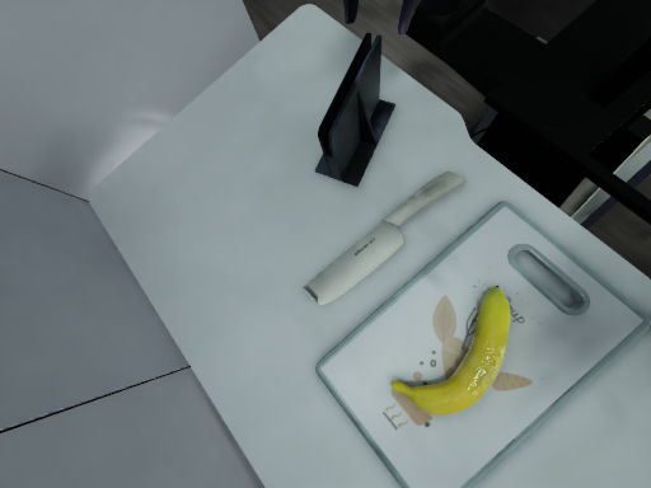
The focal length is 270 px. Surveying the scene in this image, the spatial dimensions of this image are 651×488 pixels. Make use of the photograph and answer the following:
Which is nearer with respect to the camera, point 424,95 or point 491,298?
point 491,298

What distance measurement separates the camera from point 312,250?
42.5 centimetres

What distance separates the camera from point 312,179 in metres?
0.451

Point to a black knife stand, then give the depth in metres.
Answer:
[349, 136], 0.385 metres

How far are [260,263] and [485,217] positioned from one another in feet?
1.136

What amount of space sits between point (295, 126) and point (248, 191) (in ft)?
0.473

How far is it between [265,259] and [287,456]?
28.1cm

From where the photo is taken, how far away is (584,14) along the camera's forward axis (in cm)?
43.2

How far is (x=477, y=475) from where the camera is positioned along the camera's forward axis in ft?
1.052

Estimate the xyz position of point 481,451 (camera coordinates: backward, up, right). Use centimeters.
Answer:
(-32.5, -25.4, 19.0)

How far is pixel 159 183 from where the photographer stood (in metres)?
0.501

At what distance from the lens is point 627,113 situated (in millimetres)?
389

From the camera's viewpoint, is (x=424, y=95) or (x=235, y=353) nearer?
(x=235, y=353)

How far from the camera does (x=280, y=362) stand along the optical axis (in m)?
0.397

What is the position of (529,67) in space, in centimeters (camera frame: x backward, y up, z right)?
(-42.8, 28.3, 32.8)

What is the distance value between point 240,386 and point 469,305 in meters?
0.350

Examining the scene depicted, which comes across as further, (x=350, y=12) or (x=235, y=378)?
(x=235, y=378)

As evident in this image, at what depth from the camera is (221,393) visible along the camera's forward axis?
1.318ft

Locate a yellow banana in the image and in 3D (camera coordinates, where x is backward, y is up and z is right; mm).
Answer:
[435,397], at (-317, -182, 131)
